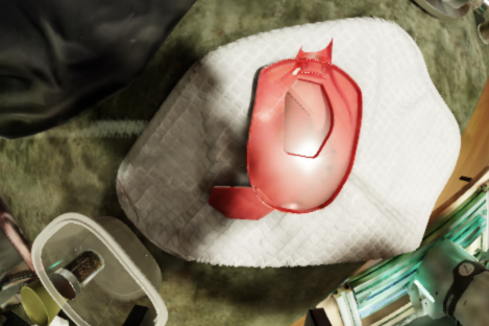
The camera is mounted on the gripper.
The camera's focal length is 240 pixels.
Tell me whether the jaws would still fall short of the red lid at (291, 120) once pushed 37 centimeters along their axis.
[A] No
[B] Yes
A
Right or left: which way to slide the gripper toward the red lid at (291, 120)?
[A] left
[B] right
B
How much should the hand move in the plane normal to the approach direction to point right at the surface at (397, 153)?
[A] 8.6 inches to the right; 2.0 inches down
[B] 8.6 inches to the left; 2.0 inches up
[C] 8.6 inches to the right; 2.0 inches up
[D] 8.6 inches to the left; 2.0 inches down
C
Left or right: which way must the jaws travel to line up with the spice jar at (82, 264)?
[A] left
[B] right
A
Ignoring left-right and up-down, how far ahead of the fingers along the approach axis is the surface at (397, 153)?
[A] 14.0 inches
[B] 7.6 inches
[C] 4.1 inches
B
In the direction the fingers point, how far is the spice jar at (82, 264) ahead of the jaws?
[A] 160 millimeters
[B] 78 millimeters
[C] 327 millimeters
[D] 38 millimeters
A
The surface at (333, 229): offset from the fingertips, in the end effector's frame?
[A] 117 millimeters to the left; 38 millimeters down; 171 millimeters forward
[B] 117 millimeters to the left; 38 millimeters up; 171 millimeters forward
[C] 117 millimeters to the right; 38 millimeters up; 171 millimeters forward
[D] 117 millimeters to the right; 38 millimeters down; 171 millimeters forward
D
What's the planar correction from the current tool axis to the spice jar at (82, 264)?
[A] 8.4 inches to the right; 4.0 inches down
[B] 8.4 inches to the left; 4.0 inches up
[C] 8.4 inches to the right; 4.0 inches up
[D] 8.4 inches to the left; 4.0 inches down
D
